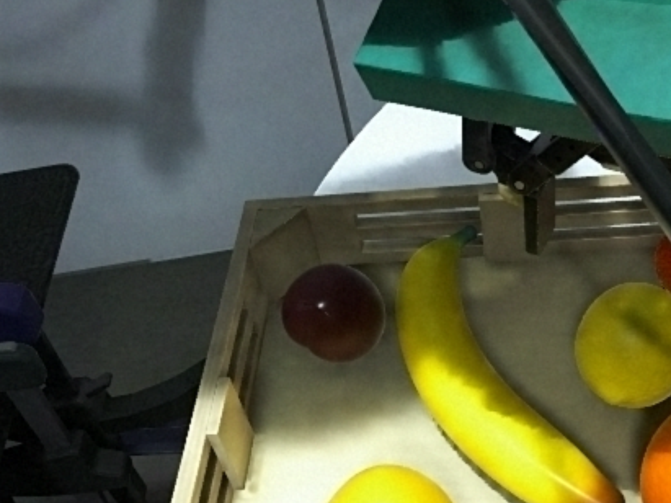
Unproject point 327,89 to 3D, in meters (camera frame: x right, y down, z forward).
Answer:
(-0.013, -0.258, 1.407)

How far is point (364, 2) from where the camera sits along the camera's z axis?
4.266 feet

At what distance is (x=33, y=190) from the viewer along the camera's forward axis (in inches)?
24.47

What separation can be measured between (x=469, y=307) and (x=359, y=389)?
77mm

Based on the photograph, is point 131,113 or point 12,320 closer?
point 12,320

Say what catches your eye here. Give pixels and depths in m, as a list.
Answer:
- yellow banana [467, 378]: 0.416 m
- yellow lemon [619, 332]: 0.401 m
- dark red fruit [345, 320]: 0.447 m

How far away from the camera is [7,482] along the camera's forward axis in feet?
1.734

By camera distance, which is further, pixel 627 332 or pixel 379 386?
pixel 379 386

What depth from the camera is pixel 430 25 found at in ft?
0.777

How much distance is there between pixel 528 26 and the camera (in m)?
0.093

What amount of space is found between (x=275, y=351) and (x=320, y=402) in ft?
0.147

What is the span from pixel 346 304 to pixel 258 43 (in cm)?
96.6

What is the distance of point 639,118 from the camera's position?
0.207m

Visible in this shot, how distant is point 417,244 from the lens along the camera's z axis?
1.706 feet

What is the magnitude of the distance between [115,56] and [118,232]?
37.4 centimetres

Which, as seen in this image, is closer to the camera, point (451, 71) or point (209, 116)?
point (451, 71)

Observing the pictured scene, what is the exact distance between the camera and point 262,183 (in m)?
1.542

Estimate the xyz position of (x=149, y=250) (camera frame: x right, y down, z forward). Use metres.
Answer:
(-0.340, -0.002, 1.645)
